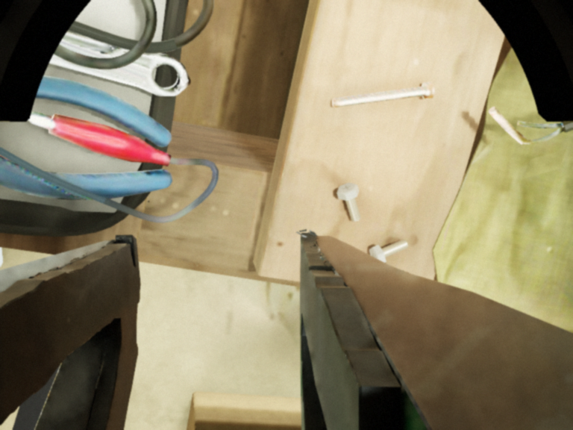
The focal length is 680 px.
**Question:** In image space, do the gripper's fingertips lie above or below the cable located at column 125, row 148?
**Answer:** below

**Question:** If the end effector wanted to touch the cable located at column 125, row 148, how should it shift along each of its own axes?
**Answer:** left by 5.6 centimetres, down by 4.9 centimetres, forward by 17.1 centimetres

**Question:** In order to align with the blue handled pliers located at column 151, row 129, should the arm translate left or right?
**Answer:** left

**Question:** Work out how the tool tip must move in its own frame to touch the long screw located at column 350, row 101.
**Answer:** right by 4.1 centimetres, down by 4.5 centimetres, forward by 22.0 centimetres

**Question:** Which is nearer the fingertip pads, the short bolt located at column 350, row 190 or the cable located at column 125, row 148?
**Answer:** the cable

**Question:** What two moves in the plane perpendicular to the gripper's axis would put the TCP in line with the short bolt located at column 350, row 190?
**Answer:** right by 4.1 centimetres, down by 8.6 centimetres

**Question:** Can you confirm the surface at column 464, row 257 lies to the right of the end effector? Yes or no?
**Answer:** yes

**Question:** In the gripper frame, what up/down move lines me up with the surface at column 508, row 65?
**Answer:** down by 3.9 centimetres

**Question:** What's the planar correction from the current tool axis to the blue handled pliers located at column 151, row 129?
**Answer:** left by 4.6 centimetres, down by 4.4 centimetres

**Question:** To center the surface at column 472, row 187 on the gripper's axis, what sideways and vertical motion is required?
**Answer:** right by 11.0 centimetres, down by 9.9 centimetres

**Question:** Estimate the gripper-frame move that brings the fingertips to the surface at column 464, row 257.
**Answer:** right by 10.8 centimetres, down by 13.8 centimetres, forward by 23.0 centimetres

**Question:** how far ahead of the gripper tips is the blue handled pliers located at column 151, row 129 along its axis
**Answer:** 17.9 centimetres

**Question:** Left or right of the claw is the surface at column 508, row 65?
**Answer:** right

